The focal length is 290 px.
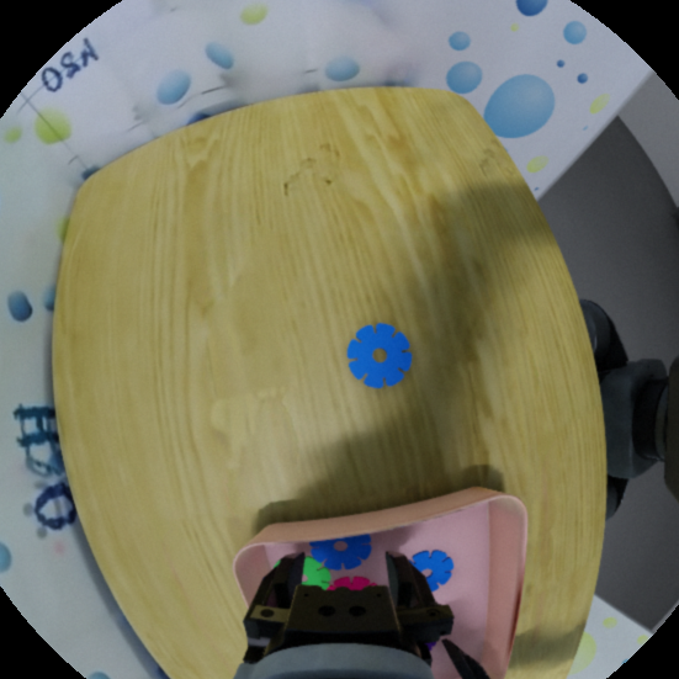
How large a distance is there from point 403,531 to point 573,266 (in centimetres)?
142.0

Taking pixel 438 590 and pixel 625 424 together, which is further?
pixel 625 424

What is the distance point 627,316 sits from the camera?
95.5 cm

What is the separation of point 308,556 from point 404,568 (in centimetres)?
7.8

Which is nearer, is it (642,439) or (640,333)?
(642,439)

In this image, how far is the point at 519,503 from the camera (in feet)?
0.419

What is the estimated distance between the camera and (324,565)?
0.503ft

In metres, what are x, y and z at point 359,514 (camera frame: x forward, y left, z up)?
(0.161, -0.012, -0.113)

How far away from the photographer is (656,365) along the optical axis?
0.600 feet

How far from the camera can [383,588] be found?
0.077 metres

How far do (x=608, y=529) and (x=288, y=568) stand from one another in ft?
5.683

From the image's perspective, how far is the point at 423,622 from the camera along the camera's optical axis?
0.063 meters

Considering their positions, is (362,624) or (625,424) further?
(625,424)

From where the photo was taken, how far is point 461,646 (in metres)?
0.132

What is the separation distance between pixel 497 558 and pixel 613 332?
0.951ft

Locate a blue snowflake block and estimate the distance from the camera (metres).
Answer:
(364,357), 0.182 metres

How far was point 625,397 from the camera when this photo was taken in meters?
0.189

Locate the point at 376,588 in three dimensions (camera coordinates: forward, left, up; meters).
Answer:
(0.077, -0.013, -0.091)
